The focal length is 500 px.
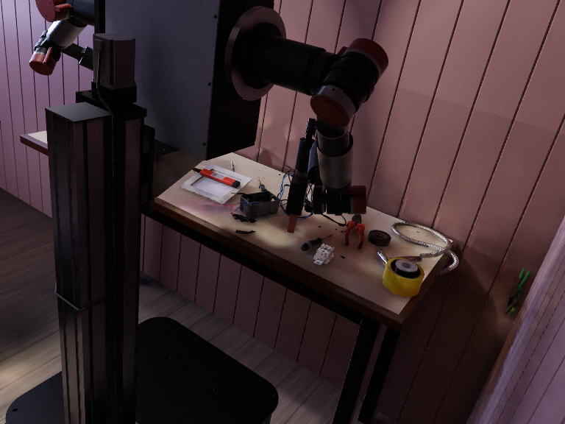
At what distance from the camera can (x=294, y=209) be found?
4.373 feet

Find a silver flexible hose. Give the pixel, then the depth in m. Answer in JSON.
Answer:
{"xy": [445, 268], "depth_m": 1.429}

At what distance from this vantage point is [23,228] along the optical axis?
8.681 feet

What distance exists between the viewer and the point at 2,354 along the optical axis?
6.176 ft

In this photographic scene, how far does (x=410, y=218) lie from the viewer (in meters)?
1.599

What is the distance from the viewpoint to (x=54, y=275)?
2.340 m

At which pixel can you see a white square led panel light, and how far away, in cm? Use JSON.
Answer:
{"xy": [206, 190], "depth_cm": 157.0}

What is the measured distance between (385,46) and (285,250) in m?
0.677

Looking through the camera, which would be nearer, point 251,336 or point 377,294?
point 377,294

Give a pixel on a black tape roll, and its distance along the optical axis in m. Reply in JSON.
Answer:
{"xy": [383, 241], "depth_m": 1.431}

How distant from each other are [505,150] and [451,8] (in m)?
0.414

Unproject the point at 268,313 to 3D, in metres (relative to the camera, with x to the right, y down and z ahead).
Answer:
(-0.060, 0.425, 2.079)

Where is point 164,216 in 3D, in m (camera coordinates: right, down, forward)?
(-0.374, 0.013, 1.579)

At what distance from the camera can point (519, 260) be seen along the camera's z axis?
1454 millimetres

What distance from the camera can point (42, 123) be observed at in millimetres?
2535

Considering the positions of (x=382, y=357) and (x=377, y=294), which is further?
(x=382, y=357)

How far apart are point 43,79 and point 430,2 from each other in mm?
1883

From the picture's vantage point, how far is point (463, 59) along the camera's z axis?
1370 millimetres

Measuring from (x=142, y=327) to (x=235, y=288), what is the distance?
535 mm

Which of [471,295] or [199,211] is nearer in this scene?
[199,211]
